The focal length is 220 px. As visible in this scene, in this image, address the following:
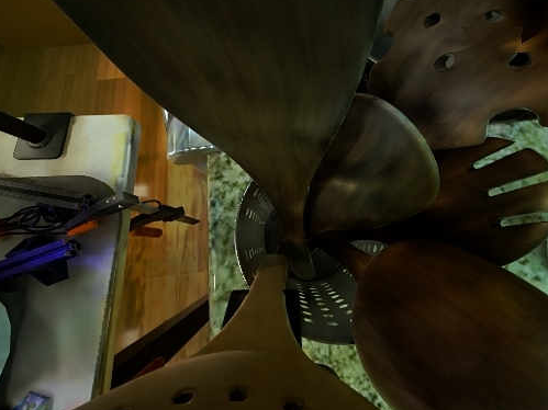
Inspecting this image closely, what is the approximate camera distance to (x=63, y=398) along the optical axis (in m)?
0.311

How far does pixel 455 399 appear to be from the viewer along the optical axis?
0.224 ft

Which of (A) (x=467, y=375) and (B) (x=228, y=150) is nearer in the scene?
(A) (x=467, y=375)

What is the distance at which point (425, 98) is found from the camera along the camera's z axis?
0.080m

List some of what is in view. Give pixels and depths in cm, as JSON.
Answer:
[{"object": "wooden spoon", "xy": [493, 336], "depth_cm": 6.5}]

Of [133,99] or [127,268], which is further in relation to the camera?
[133,99]

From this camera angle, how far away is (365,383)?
0.275 meters

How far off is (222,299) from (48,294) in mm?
247

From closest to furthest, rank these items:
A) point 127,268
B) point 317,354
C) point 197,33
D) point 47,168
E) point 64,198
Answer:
point 197,33 < point 317,354 < point 64,198 < point 47,168 < point 127,268

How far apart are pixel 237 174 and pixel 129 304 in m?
1.235

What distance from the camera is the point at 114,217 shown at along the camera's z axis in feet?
1.126

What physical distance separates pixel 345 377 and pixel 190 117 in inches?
13.04

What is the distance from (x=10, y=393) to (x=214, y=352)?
457 mm

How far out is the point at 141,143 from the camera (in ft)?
4.389

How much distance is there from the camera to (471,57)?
69mm

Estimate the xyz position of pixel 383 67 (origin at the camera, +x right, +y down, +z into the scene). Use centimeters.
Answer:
(5.2, -6.6, 9.3)

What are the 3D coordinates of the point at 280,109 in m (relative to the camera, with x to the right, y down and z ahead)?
(0.003, -0.035, 0.074)

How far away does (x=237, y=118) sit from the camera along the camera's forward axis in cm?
7.9
